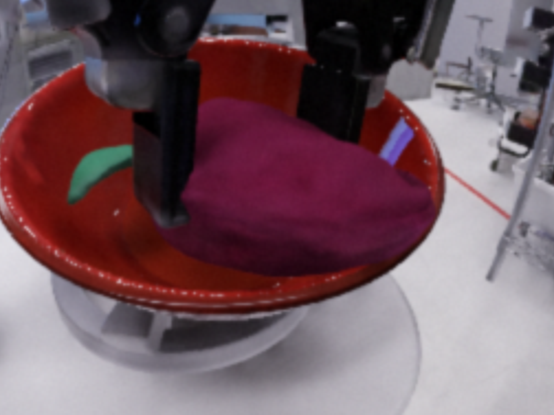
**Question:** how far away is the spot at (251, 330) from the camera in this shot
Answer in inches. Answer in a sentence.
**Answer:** The z-distance from the camera to the spot at (251, 330) is 5.6 inches.

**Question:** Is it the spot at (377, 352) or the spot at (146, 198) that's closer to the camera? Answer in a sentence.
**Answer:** In the comparison between the spot at (377, 352) and the spot at (146, 198), the closer to the camera is the spot at (146, 198).

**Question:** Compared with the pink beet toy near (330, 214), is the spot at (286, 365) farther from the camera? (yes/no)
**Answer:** Yes

